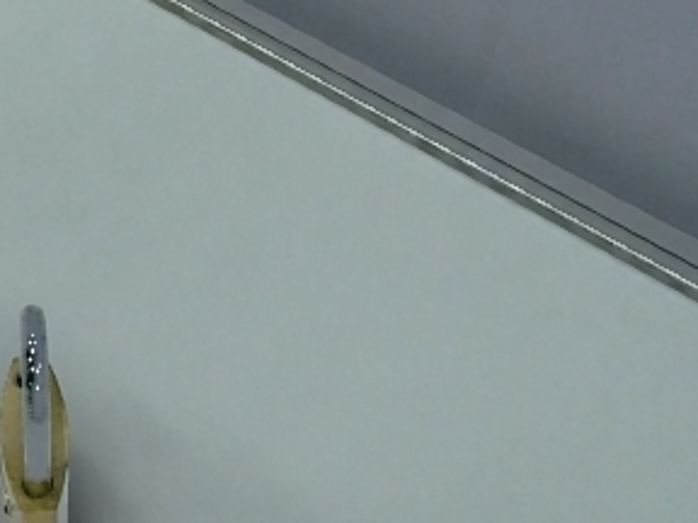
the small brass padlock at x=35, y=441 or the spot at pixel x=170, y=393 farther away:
the spot at pixel x=170, y=393
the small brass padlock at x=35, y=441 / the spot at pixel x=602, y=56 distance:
28 centimeters
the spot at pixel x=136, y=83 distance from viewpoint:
45 centimeters
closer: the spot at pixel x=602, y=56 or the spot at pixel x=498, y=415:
the spot at pixel x=498, y=415
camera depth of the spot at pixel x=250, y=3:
53 centimeters
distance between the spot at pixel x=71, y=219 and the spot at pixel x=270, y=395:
10 centimeters
